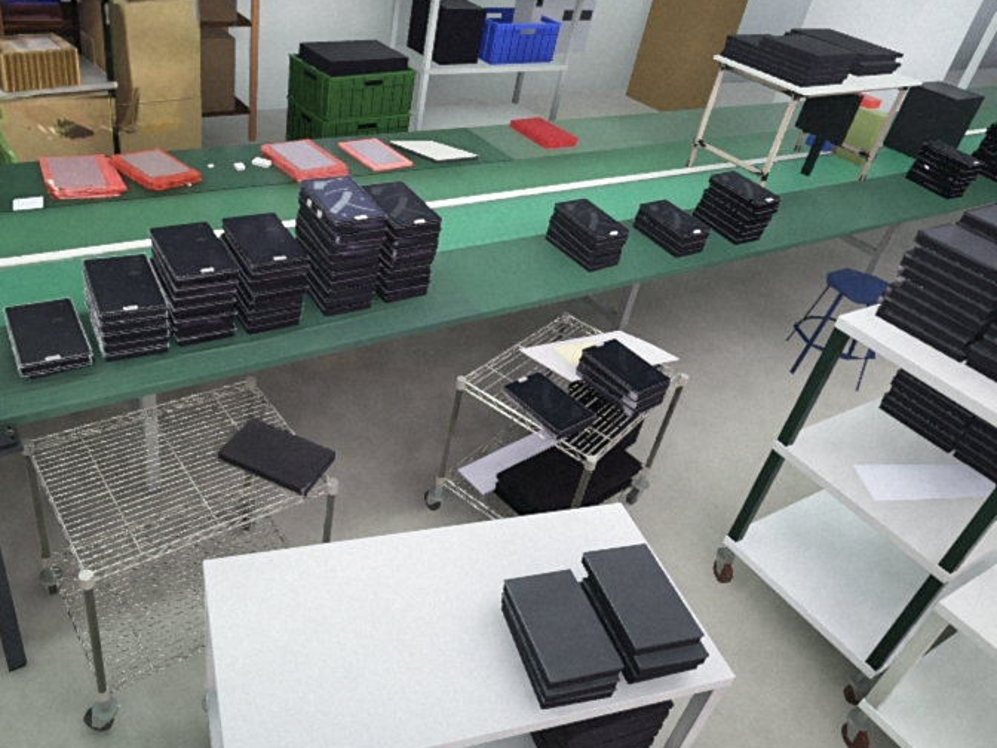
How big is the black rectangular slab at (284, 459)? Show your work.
Physical size ≈ 25.2 cm
Endpoints: (233, 437), (321, 475)
Apparent size = sqrt((321 - 233)^2 + (475 - 437)^2) = 96 px
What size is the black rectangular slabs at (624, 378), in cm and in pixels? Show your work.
Physical size ≈ 28.6 cm
Endpoints: (583, 348), (660, 404)
Apparent size = sqrt((660 - 583)^2 + (404 - 348)^2) = 95 px
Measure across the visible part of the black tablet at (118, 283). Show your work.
Physical size ≈ 15.9 cm
Endpoints: (90, 287), (157, 279)
Apparent size = sqrt((157 - 90)^2 + (287 - 279)^2) = 67 px
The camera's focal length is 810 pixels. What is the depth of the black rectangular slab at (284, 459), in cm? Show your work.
Distance from the camera = focal length * physical size / apparent size = 810 * 25.2 / 96 = 212.6 cm
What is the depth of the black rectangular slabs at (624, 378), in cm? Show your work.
Distance from the camera = focal length * physical size / apparent size = 810 * 28.6 / 95 = 243.9 cm
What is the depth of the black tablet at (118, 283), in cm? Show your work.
Distance from the camera = focal length * physical size / apparent size = 810 * 15.9 / 67 = 192.2 cm
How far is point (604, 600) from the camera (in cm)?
166.1
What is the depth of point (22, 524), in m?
2.480
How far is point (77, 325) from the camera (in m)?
2.022
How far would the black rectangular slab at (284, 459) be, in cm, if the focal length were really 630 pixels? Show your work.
Distance from the camera = focal length * physical size / apparent size = 630 * 25.2 / 96 = 165.4 cm
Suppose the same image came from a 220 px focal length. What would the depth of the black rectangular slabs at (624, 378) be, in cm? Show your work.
Distance from the camera = focal length * physical size / apparent size = 220 * 28.6 / 95 = 66.2 cm
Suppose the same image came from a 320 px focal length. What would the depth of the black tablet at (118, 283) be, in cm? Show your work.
Distance from the camera = focal length * physical size / apparent size = 320 * 15.9 / 67 = 75.9 cm
